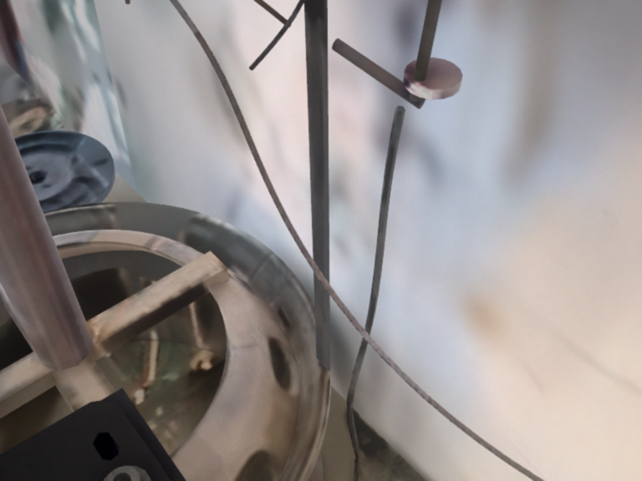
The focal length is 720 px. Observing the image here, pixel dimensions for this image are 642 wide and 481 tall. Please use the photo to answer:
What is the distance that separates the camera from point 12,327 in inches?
45.27

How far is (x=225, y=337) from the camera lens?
122.4 centimetres

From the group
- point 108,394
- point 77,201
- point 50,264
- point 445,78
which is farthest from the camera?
point 77,201

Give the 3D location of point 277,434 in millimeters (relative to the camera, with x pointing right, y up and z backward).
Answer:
(-52, -236, -871)

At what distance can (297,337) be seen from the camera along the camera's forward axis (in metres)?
0.98

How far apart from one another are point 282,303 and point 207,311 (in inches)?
8.73

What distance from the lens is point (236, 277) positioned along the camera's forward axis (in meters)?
1.02

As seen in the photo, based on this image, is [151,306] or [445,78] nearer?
[445,78]

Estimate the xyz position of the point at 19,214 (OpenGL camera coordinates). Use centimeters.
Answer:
(-28.0, 2.4, -66.7)

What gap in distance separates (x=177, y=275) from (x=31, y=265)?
25.0 centimetres

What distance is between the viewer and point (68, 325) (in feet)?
2.60

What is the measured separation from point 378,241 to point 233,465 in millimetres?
317

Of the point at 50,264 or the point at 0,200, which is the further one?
the point at 50,264

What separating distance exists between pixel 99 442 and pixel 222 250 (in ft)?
2.85

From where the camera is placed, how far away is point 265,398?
86.7cm

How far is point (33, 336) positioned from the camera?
789 mm

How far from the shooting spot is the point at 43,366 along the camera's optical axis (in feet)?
2.74
